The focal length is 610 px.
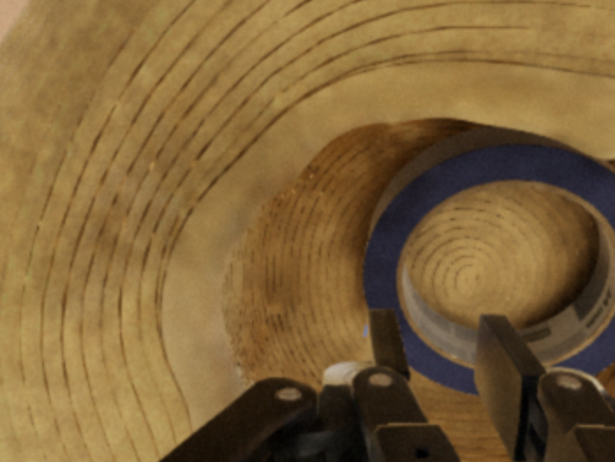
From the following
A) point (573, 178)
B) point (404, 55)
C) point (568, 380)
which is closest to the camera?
point (568, 380)

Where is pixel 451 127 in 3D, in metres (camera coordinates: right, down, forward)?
(0.057, -0.041, 0.242)

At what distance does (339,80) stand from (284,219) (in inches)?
4.26

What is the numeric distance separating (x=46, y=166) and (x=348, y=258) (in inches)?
6.22

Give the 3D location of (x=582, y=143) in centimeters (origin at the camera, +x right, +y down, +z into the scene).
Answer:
(7.4, -2.3, 16.3)

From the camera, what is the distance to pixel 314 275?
0.881 ft

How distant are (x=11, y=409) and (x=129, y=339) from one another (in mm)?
32

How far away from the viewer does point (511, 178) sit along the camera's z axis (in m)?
0.211

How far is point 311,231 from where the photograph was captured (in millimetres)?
263

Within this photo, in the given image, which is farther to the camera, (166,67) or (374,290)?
(374,290)

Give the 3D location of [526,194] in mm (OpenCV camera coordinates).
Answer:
(90, -15, 253)

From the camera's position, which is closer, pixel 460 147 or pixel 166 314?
pixel 166 314

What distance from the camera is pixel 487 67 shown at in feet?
0.492

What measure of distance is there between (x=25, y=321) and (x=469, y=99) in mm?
121

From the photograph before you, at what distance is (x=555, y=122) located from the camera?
0.159m

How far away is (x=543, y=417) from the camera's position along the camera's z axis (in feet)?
0.405

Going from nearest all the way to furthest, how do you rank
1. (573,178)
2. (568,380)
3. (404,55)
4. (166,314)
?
(568,380) < (404,55) < (166,314) < (573,178)

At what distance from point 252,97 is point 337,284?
0.135m

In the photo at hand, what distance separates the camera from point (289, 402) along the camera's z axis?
11.5 cm

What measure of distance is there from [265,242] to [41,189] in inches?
5.05

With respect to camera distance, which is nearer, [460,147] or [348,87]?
[348,87]

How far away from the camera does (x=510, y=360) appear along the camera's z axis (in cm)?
13.9

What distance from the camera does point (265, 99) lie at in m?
0.153
